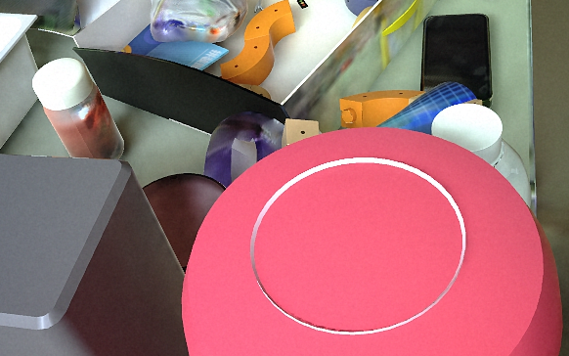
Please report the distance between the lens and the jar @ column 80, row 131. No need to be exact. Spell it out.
Seventy-nine centimetres.
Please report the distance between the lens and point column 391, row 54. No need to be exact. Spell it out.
Eighty-eight centimetres.
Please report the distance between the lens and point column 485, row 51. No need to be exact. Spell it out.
Eighty-four centimetres.
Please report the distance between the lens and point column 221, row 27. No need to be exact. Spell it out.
Eighty-nine centimetres.
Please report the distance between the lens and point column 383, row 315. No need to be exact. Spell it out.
Twenty-nine centimetres.
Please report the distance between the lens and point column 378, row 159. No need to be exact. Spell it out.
Thirty-four centimetres.
